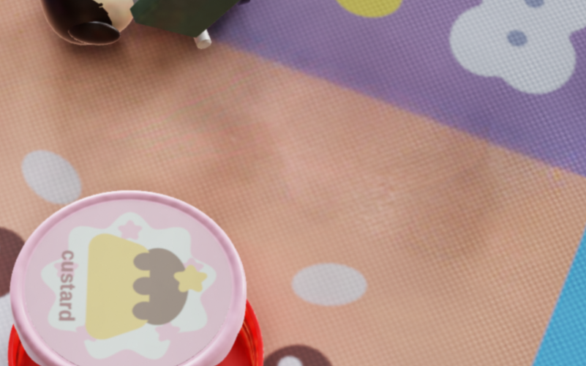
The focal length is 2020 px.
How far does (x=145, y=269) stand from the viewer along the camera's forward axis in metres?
0.49

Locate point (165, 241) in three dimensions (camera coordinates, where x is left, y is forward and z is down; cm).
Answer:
(3.1, 49.5, 1.4)

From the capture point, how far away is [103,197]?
1.643 feet

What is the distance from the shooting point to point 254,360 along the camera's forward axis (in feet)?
1.69

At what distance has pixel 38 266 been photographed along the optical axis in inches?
19.23

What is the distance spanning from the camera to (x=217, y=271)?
1.609ft

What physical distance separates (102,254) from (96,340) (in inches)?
0.96

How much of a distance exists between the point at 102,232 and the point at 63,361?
0.04m

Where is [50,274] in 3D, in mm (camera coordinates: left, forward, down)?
(59, 487, 22)

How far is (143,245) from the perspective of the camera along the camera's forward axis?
1.620 feet

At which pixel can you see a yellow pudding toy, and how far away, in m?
(120, 320), 0.481 m

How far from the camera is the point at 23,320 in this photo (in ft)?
1.57

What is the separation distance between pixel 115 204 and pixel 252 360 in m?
0.06

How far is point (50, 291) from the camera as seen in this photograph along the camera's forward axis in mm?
485
